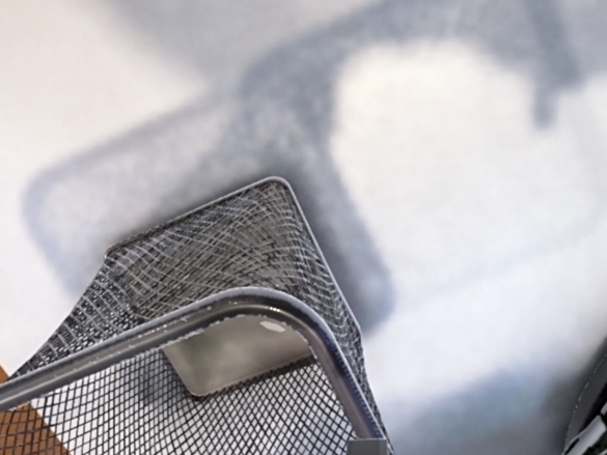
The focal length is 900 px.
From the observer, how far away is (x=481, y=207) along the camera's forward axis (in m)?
0.30

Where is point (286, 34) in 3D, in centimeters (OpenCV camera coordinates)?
(-0.5, -6.0, 27.8)

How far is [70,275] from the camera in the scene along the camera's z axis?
31.5 centimetres

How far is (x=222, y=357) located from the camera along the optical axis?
32.5cm

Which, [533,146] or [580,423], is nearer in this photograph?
[533,146]

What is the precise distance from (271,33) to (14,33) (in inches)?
3.10

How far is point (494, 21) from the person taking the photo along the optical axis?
0.27 m

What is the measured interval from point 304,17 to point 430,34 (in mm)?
39

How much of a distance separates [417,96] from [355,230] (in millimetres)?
51

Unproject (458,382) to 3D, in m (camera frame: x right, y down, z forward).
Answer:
(0.057, 0.057, 0.330)

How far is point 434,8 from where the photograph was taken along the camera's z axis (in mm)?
273

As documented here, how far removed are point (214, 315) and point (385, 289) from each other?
13.1 centimetres

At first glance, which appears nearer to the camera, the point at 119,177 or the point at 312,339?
the point at 312,339

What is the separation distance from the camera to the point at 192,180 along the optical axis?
11.79 inches

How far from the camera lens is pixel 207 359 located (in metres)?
0.33

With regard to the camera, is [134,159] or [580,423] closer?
[134,159]

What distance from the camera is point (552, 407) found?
33.4cm
